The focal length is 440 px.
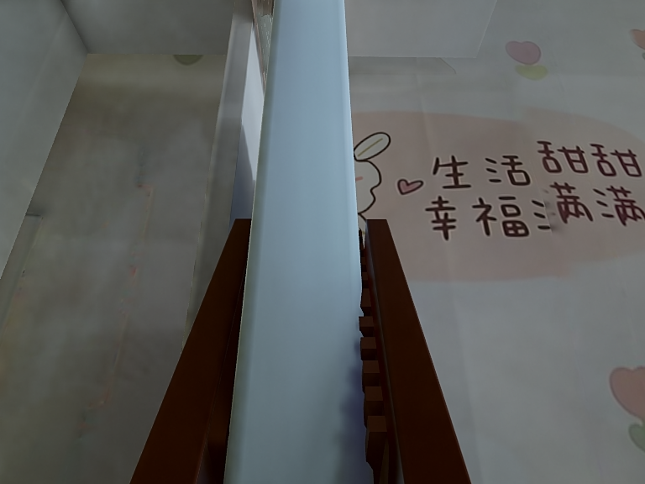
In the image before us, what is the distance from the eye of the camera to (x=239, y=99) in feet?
0.513

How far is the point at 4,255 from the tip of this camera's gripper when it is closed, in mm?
285

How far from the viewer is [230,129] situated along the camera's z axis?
0.490 ft

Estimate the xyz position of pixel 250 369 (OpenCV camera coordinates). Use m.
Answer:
(-0.008, 0.015, 0.052)

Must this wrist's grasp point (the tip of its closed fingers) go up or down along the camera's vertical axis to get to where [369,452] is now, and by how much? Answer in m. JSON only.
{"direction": "down", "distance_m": 0.020}

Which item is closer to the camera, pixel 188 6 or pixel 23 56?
pixel 23 56

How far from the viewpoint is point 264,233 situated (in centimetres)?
6.3

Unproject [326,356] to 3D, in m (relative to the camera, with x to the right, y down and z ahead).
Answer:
(0.001, 0.015, 0.058)

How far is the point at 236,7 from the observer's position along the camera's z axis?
0.182 metres

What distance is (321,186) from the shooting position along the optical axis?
0.244ft

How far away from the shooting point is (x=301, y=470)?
49mm

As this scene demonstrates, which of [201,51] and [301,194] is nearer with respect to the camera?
[301,194]

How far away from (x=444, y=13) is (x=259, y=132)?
0.811ft

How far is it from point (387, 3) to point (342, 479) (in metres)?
0.373

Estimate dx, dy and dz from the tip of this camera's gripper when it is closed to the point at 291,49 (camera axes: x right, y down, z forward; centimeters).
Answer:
(-0.4, -4.4, 0.0)

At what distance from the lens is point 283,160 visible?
73mm

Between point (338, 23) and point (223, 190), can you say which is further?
point (223, 190)

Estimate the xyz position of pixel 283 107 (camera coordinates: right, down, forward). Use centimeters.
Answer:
(-0.7, -2.4, 7.9)

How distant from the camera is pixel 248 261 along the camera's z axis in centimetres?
6.2

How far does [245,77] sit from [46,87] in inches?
9.97

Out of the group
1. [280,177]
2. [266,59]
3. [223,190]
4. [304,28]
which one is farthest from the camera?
[266,59]

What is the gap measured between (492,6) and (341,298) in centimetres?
37.2

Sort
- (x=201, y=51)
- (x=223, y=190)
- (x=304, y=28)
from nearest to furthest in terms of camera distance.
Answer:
(x=304, y=28)
(x=223, y=190)
(x=201, y=51)

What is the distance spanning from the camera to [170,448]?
0.155 ft

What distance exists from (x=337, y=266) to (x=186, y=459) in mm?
33

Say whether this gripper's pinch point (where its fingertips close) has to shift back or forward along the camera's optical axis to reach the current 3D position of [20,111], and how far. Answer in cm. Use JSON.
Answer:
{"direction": "forward", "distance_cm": 21.4}
